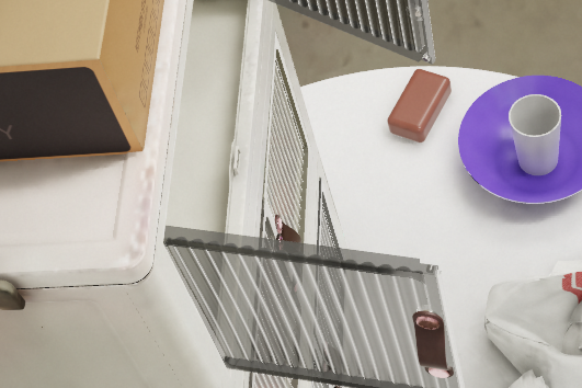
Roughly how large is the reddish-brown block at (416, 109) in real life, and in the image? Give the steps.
Real size ≈ 10.2 cm
Edges: (402, 136), (436, 73)
Size in pixels = √((436 − 402)² + (136 − 73)²) = 72 px
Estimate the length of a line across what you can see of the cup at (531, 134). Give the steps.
Real size ≈ 6.0 cm
Edges: (512, 134), (560, 134)
Size in pixels = 560 − 512 = 48 px
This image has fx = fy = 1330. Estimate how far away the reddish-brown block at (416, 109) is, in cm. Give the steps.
Depth = focal length × real size / size in pixels = 1330 × 10.2 / 72 = 188.4 cm
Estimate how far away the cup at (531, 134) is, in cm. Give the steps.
Depth = focal length × real size / size in pixels = 1330 × 6.0 / 48 = 166.2 cm
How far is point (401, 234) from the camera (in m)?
1.738
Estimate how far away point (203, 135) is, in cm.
120.5
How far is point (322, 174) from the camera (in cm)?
153.5
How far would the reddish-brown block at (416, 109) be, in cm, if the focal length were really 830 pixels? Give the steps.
Depth = focal length × real size / size in pixels = 830 × 10.2 / 72 = 117.6 cm
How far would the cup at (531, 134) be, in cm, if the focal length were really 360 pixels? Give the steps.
Depth = focal length × real size / size in pixels = 360 × 6.0 / 48 = 45.0 cm
